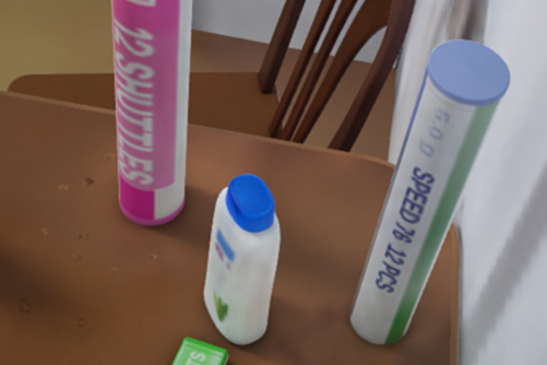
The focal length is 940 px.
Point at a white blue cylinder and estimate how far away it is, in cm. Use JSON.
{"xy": [450, 131], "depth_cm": 75.3}
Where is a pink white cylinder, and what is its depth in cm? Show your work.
Location: (144, 23)
Opposite edges: (114, 82), (188, 82)
Apparent size = 188 − 114 = 74 px
Real size ≈ 6.9 cm
Distance = focal length × real size ÷ apparent size = 940 × 6.9 ÷ 74 = 87.6 cm
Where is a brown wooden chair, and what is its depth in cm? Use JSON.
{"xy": [230, 109], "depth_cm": 162.9}
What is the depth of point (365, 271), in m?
0.955
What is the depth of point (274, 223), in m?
0.868
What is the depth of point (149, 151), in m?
0.959
